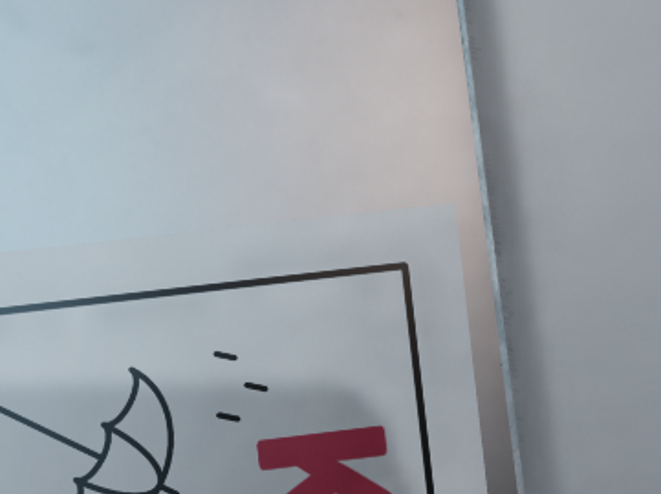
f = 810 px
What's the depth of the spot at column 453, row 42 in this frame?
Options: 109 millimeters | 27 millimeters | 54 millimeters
109 millimeters

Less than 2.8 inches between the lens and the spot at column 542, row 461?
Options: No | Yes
No

